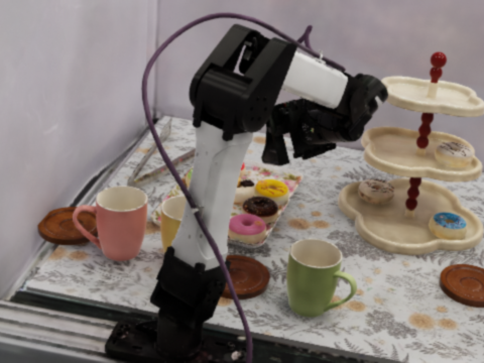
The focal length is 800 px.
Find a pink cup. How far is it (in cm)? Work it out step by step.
Position in the image: (123, 226)
Edge pixels: (94, 243), (145, 193)
Span in the image = sqrt((145 - 94)^2 + (243 - 193)^2) = 71 px
Actual span: about 11.6 cm
Depth = focal length * actual span / span in the image = 800 * 11.6 / 71 = 130.7 cm
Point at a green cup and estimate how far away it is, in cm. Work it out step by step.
Position in the image: (314, 268)
Edge pixels: (296, 241), (330, 309)
Span in the image = sqrt((330 - 296)^2 + (309 - 241)^2) = 76 px
Actual span: about 11.8 cm
Depth = focal length * actual span / span in the image = 800 * 11.8 / 76 = 124.2 cm
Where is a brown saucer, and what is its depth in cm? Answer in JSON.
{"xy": [471, 291], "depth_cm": 134.7}
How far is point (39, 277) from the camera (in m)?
1.26
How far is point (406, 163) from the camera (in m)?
1.46
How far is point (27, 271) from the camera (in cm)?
133.0
